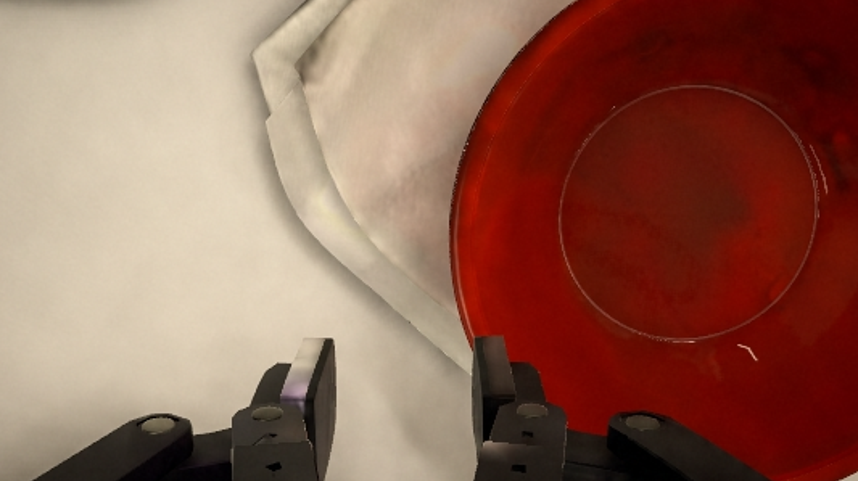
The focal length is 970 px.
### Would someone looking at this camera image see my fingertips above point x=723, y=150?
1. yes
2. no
2. no

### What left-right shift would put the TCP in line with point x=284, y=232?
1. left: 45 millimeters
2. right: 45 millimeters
1. left: 45 millimeters

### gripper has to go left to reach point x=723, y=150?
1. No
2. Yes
1. No

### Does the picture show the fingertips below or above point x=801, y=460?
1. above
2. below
1. above

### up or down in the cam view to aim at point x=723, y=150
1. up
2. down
1. up

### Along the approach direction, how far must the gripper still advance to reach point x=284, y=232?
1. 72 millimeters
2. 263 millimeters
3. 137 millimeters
3. 137 millimeters

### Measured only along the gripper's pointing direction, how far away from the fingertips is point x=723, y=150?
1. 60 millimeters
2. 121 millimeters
2. 121 millimeters

